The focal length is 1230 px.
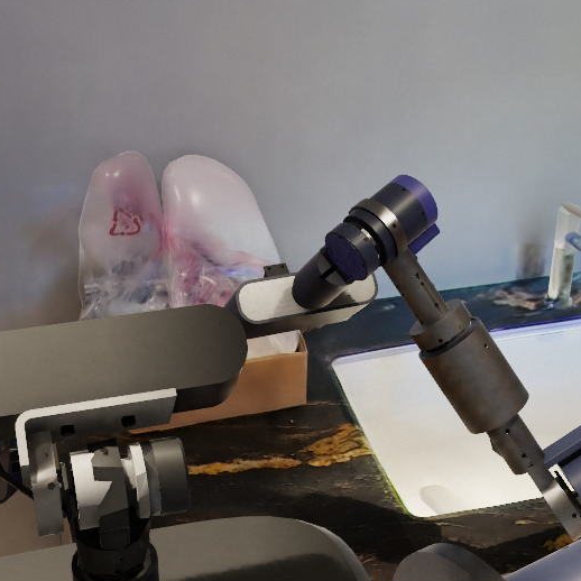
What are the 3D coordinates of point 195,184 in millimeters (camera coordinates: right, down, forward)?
(-120, -134, 1562)

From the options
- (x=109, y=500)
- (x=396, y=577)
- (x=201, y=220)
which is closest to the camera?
(x=109, y=500)

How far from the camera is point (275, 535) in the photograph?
733 mm

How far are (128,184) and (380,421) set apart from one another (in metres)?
0.478

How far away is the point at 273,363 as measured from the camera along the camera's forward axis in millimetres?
1530

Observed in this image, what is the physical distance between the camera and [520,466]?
123.5cm

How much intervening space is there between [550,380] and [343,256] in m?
0.674

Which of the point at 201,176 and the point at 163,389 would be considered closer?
the point at 163,389

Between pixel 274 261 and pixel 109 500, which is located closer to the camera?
pixel 109 500

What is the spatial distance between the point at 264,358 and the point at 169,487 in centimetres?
93.5

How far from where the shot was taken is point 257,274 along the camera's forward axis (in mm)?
1574

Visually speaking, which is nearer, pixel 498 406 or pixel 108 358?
pixel 108 358

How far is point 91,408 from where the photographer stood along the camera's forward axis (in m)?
0.588

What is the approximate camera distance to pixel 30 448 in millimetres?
585

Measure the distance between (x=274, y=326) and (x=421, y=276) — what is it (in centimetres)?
20.3

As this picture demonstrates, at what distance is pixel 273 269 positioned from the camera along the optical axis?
4.587ft

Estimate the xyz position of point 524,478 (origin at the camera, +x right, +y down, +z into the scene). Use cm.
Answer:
(31.8, 25.6, 167.3)

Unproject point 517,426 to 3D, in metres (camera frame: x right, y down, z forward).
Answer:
(0.227, 0.136, 1.228)

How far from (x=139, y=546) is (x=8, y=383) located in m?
0.103

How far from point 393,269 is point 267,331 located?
208 millimetres

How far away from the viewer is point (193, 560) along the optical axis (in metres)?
0.715

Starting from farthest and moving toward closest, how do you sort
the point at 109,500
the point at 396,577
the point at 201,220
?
the point at 201,220 > the point at 396,577 > the point at 109,500

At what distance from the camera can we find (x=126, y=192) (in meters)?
1.507
